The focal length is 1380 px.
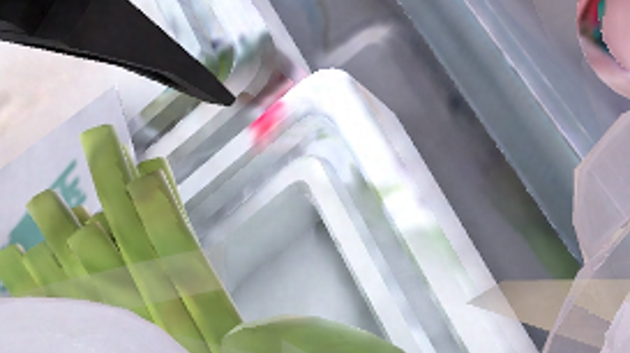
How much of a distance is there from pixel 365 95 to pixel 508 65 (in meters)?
0.058

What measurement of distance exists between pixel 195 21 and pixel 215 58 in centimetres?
2.5

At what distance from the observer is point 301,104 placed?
1.841 feet

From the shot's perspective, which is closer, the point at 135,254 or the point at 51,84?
the point at 135,254

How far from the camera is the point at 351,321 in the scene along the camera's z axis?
54.6cm

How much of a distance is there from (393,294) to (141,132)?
160 mm

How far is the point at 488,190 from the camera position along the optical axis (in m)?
0.557

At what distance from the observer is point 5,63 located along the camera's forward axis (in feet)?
2.357

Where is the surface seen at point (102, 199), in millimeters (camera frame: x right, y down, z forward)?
(-81, 9, 524)

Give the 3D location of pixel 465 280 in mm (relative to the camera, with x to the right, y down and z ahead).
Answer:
(54, 37, 495)

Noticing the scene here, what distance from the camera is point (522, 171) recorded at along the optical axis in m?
0.529

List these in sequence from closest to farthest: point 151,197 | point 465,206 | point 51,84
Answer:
point 151,197 < point 465,206 < point 51,84

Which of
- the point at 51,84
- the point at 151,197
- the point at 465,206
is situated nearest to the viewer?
the point at 151,197

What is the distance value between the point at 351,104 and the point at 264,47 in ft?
0.193

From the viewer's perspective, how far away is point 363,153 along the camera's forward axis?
0.536m

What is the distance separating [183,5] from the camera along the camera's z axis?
2.073 feet

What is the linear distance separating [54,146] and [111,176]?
110mm

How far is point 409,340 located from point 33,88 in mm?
287

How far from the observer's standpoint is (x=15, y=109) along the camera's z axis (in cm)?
70.1

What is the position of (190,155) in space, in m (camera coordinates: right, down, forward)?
(-0.054, -0.009, 0.592)

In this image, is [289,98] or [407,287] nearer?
[407,287]

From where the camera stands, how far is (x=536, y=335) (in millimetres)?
523
